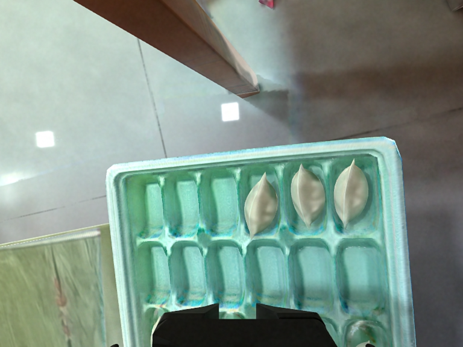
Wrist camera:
Determine the length of the dumpling located at (310, 194). Give it in centimeters.

4.5

how wide the dumpling located at (310, 194) is? Give it in centimeters.

2.5

What's the depth of the dumpling located at (310, 194) in this frame? Give it in centimeters.

21.0

